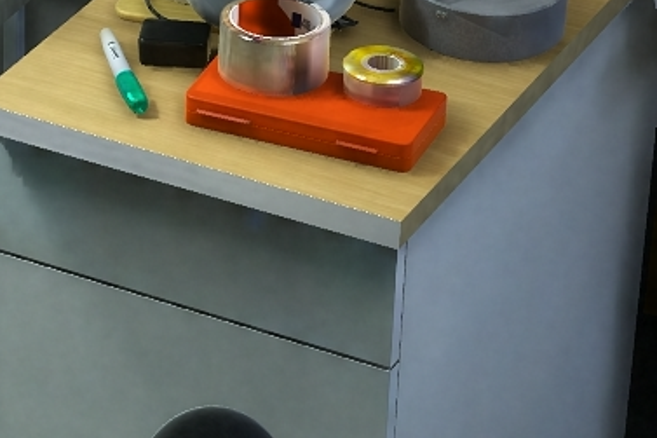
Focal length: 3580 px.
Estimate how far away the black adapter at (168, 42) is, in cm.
304.1
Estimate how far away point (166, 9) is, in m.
3.115
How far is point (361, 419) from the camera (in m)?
2.978
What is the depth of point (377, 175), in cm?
289.4
